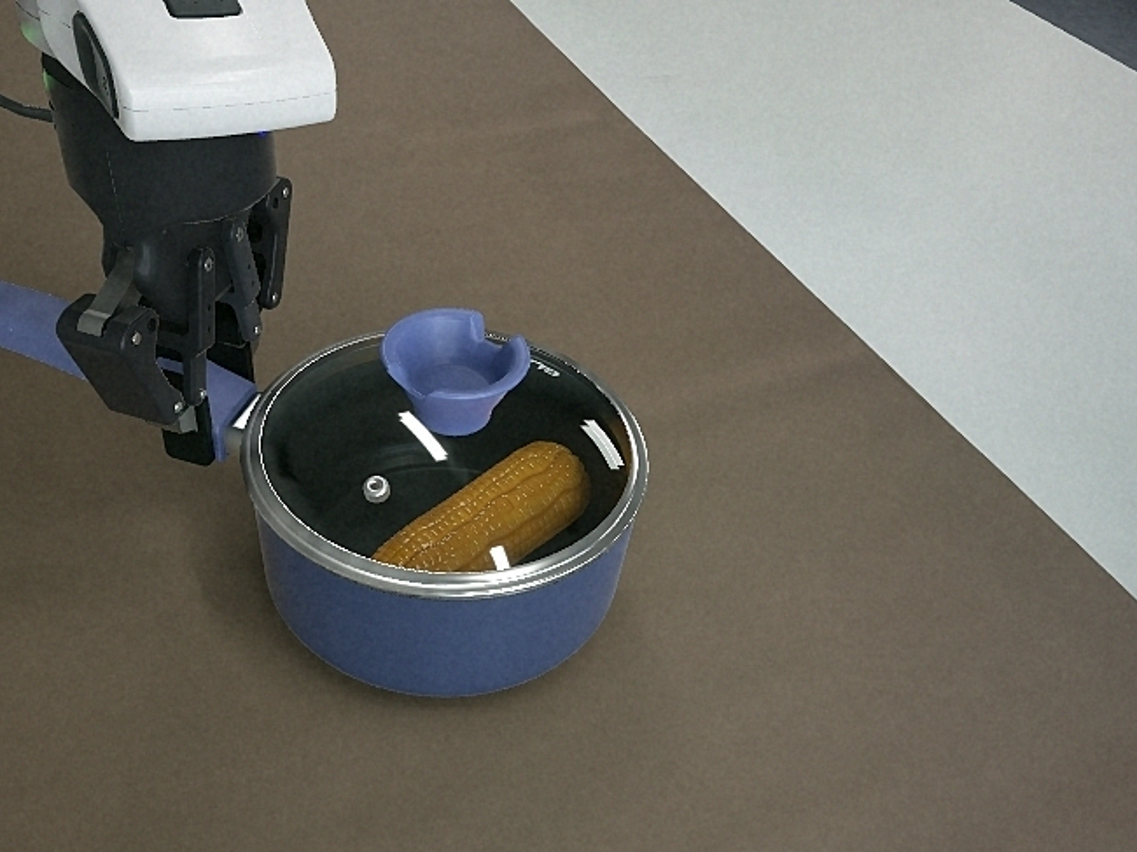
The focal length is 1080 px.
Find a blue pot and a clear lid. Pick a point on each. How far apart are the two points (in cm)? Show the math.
Blue pot: pixel (345, 623), depth: about 43.1 cm
Clear lid: pixel (418, 432), depth: about 44.1 cm
Offset across the image: about 8.2 cm
Depth offset = 44.1 - 43.1 = 1.0 cm
Distance = sqrt(offset across the image^2 + depth offset^2) = sqrt(8.2^2 + 1.0^2) = 8.3 cm
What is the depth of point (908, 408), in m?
0.661
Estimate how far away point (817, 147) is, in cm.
91.5
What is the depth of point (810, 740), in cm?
47.9
